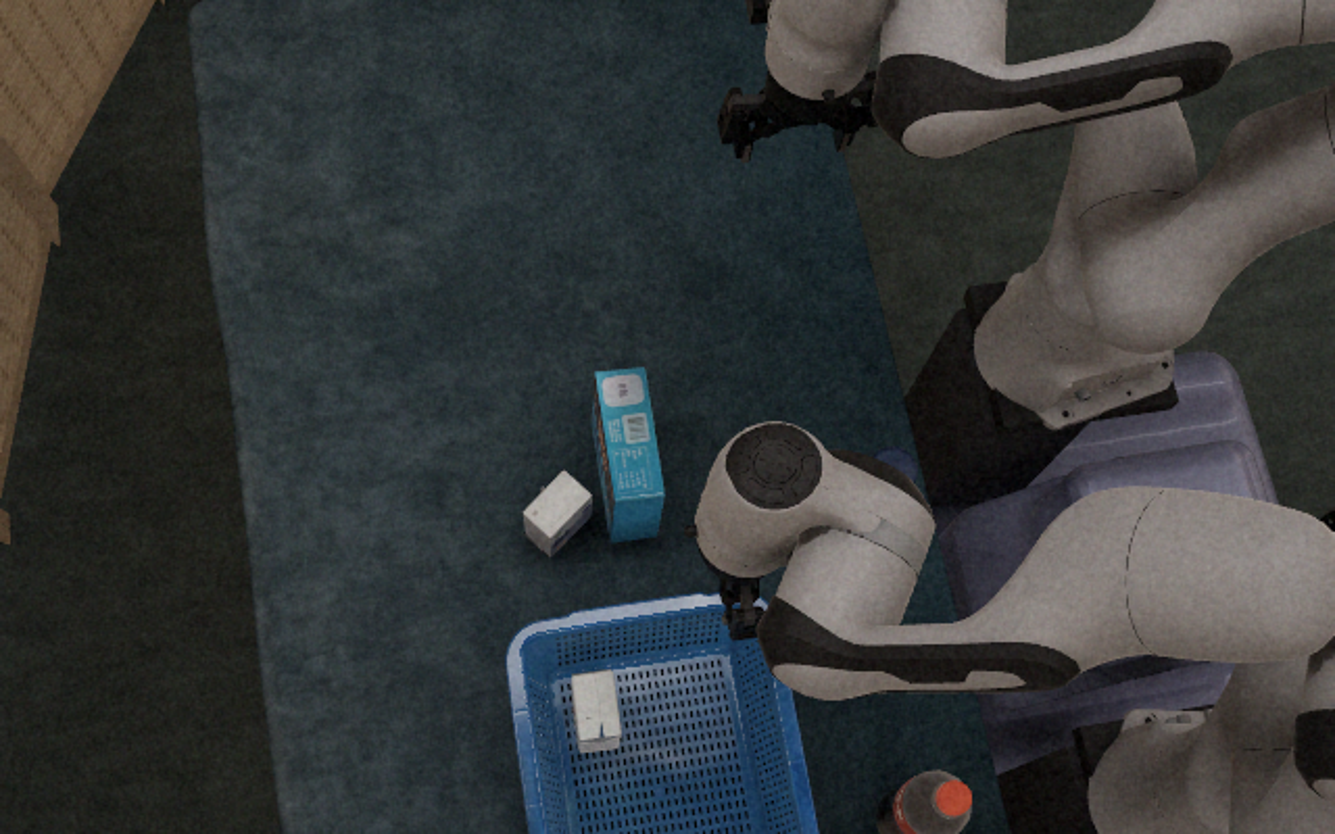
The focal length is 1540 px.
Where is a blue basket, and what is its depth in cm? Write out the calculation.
Location: (543, 655)
Edge pixels: (515, 747), (794, 707)
Size in pixels = sqrt((794 - 515)**2 + (747 - 707)**2) = 282 px
Physical size ~ 27.1 cm
Distance from the camera = focal length * physical size / size in pixels = 1540 * 27.1 / 282 = 148.0 cm
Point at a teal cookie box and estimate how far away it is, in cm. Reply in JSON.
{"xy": [624, 395], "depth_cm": 153.7}
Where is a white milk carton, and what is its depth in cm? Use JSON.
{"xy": [599, 705], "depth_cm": 148.6}
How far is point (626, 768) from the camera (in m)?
1.571
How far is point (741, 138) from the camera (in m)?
1.409
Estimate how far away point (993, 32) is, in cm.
117.1
